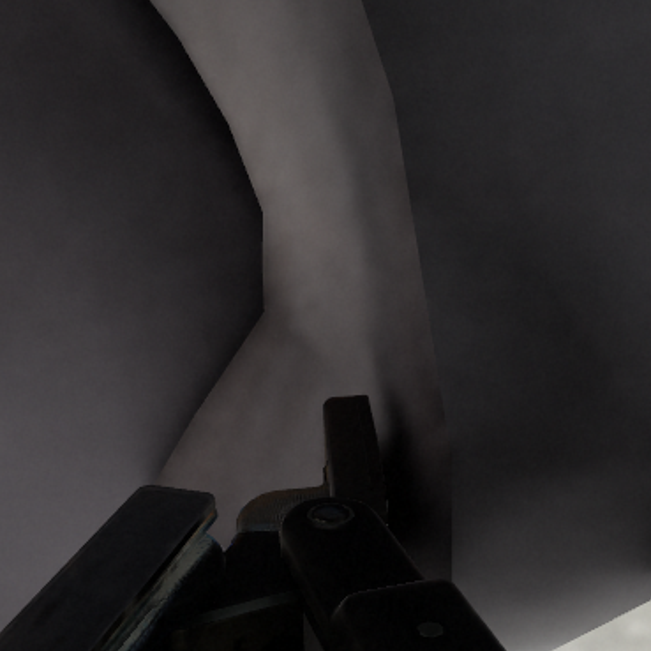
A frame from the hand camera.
Operator: Compute the depth of the spot at 67,516 in camera coordinates. No need to be exact.
Robot: 49 cm
Operator: Which of these is closer to the viewer: the spot at 316,650 or the spot at 41,276?
Robot: the spot at 316,650
Operator: What's the depth to the spot at 360,387? No need to be exact.
Robot: 20 cm
Operator: What's the camera's distance to the spot at 558,583? No need to be exact.
Robot: 15 cm
Operator: So how far away from us is the spot at 360,311 in this picture? No need to be exact.
Robot: 17 cm
Operator: How far into the scene is the spot at 538,193, counting from the camera? No need to be exact.
Robot: 10 cm
Operator: Roughly how far is the spot at 316,650 from the spot at 41,276 in the actual scene? No need to be exact.
Robot: 38 cm
Operator: Based on this photo, what's the distance between the spot at 538,193 and the spot at 67,516? No need to be exact.
Robot: 42 cm
